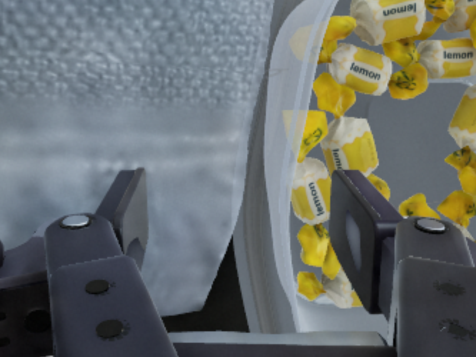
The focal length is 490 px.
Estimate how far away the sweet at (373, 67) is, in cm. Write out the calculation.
Real size ≈ 1.5 cm
Edge pixels: (366, 94), (378, 52)
Size in pixels = √((378 - 366)² + (94 - 52)²) = 44 px
Depth = focal length × real size / size in pixels = 490 × 1.5 / 44 = 16.7 cm
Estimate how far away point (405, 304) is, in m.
0.060
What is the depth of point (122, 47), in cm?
15.6
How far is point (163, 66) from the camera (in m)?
0.161
